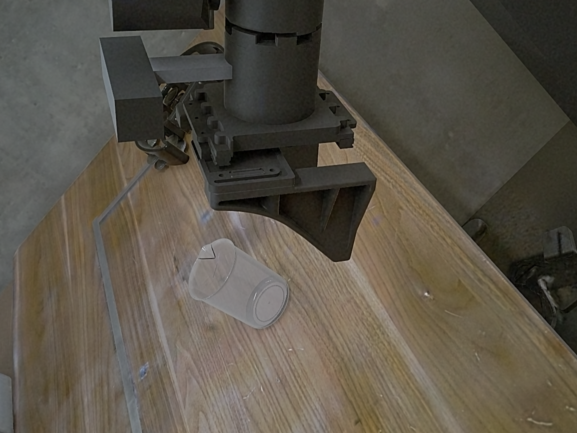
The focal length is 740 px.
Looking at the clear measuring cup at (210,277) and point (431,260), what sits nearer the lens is point (431,260).
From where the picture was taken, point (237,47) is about 42 centimetres away.
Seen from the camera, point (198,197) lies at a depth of 113 centimetres.
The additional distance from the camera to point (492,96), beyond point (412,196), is 94 centimetres.
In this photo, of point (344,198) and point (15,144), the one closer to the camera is point (344,198).
